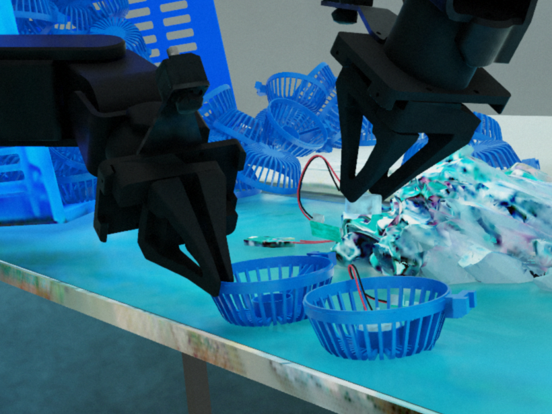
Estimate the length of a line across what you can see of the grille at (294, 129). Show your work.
True size ≈ 8.2 cm
Edges: (265, 112), (322, 146)
Apparent size = √((322 − 265)² + (146 − 112)²) = 66 px
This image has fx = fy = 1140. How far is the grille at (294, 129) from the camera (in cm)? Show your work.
Depth = focal length × true size ÷ apparent size = 1140 × 8.2 ÷ 66 = 141.6 cm
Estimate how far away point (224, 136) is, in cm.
143.4
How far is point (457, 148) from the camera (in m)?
0.717
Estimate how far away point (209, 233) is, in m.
0.779
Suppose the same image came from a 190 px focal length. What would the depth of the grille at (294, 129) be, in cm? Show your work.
Depth = focal length × true size ÷ apparent size = 190 × 8.2 ÷ 66 = 23.6 cm
